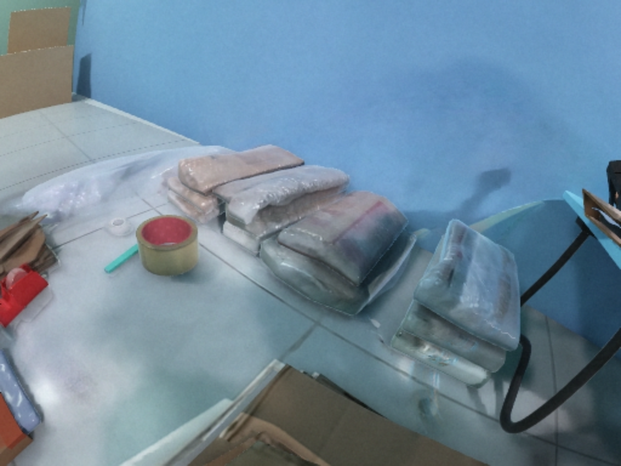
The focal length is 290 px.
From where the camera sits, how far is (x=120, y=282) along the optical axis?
1.163 feet

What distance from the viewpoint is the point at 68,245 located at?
38.1 cm

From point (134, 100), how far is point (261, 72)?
3.142 ft

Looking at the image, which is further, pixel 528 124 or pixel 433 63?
pixel 433 63

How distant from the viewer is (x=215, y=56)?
2.591 feet

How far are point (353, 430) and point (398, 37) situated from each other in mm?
659

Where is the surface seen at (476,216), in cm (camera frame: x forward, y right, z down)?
(52.4, 33.6, -3.3)

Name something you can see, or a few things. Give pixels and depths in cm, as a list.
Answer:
- tape roll [181,256]: 38.9 cm
- wrapped parcel [484,274]: 34.8 cm
- red tape dispenser [22,288]: 24.9 cm

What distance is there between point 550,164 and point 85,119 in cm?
182.1

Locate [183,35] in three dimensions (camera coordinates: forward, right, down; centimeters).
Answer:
(84.7, -47.8, -74.4)

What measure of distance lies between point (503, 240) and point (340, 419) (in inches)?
18.80

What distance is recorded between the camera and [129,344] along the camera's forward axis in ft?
0.914

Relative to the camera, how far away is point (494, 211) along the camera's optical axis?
497 millimetres

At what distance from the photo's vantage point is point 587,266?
1.293 feet

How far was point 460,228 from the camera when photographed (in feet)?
1.471

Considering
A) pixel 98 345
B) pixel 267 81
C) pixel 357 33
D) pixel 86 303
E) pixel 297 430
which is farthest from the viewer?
pixel 267 81

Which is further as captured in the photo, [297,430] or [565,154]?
[565,154]

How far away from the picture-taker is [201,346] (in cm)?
30.7
